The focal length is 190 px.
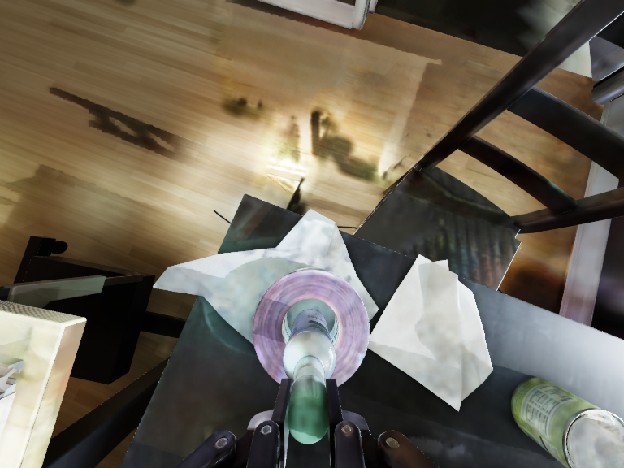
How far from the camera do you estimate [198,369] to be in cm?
28.9

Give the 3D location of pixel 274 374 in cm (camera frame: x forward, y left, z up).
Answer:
(24.2, 4.8, -18.0)

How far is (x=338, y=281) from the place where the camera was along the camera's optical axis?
0.256 metres

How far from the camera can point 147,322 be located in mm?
888

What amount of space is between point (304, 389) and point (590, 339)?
471 mm

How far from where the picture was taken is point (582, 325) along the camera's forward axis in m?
0.294

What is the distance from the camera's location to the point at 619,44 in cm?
29.3

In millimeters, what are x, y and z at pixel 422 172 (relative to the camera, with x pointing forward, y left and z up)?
(630, -366, 204)

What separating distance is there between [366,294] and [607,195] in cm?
62.2

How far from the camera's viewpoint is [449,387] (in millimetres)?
279

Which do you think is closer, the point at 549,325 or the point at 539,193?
the point at 549,325

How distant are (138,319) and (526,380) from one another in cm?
126.0

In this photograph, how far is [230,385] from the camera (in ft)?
0.937

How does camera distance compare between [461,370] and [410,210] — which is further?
[410,210]

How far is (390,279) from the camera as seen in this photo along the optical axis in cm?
30.4

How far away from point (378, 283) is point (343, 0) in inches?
67.64
